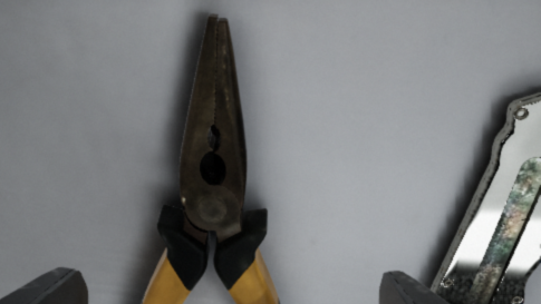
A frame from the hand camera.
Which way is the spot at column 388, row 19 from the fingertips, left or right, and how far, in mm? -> 42 mm right.
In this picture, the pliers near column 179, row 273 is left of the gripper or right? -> Left.
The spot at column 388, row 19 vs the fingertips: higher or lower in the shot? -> Higher.
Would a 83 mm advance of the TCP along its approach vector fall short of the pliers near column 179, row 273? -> No.
